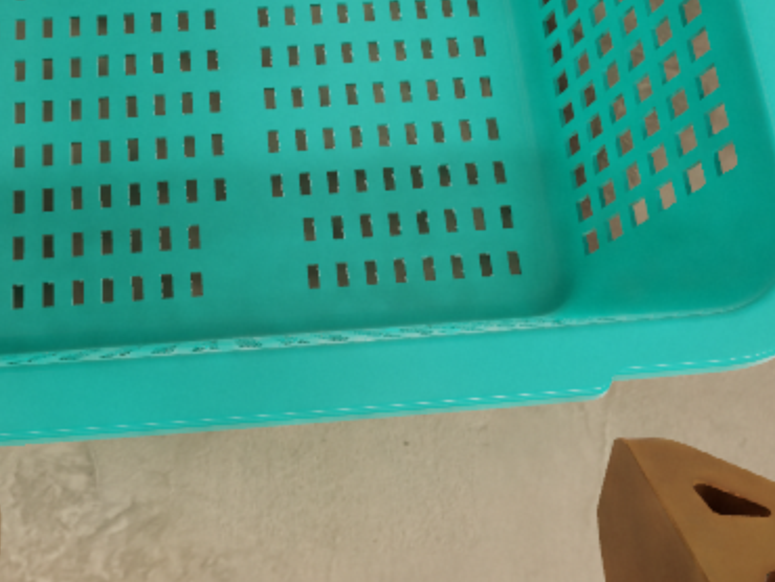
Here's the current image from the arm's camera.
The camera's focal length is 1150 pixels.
Q: Q: lateral offset of the green basket at pixel (734, 298) from the end effector's fingertips. Report lengths in cm. Format: JSON Positive means right.
A: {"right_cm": 10.1}
Q: Sideways distance, fingertips to point (334, 49), in cm? Format: JSON Count right as positive.
A: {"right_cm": 1.4}
